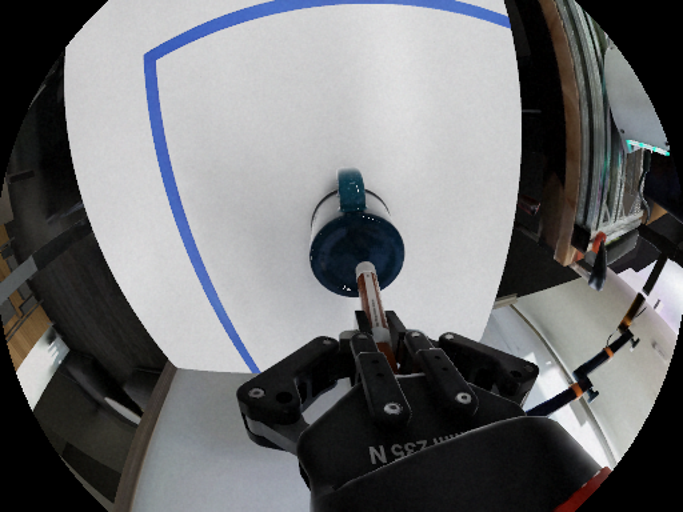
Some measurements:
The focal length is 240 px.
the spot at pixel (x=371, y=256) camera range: 23.1 cm
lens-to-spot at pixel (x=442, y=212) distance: 30.5 cm
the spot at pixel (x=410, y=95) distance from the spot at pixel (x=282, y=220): 22.7 cm
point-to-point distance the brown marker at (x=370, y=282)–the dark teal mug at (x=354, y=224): 5.5 cm
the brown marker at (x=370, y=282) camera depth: 18.8 cm
